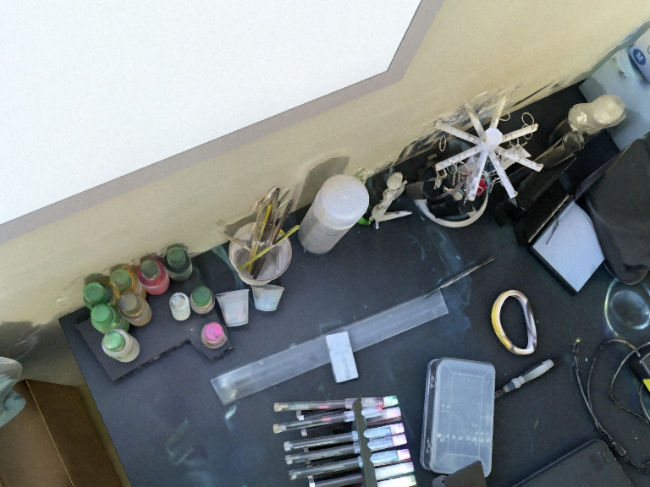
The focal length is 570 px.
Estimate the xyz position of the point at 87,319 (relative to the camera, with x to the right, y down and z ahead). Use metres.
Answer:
(-0.343, 0.109, 0.825)

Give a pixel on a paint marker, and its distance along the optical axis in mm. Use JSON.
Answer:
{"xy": [339, 464], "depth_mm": 731}

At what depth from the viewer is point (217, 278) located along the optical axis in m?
0.894

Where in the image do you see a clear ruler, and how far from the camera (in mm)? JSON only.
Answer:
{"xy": [279, 367], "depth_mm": 871}

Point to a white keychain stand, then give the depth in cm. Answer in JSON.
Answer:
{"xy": [487, 150], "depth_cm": 85.1}

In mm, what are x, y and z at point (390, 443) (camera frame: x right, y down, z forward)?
(84, 256, 730)

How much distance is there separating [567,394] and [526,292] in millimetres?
178

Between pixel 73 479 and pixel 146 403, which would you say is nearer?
pixel 146 403

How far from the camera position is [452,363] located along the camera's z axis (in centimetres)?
87.2

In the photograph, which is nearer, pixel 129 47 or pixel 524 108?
pixel 129 47

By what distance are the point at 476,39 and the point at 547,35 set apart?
175 mm

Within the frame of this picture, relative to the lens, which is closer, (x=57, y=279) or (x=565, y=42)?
(x=57, y=279)

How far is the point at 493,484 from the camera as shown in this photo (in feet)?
2.886

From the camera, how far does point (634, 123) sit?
3.413ft

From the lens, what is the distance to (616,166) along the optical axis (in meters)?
0.953

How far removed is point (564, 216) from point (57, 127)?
86.4 cm

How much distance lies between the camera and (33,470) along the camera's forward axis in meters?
1.069

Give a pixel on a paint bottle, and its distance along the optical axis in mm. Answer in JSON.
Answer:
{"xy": [150, 277], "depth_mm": 770}

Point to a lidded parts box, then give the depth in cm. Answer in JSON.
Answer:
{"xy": [470, 440], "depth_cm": 84.5}

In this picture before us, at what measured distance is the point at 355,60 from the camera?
1.797ft

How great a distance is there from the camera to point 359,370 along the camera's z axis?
892 millimetres

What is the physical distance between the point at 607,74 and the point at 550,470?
0.701 m
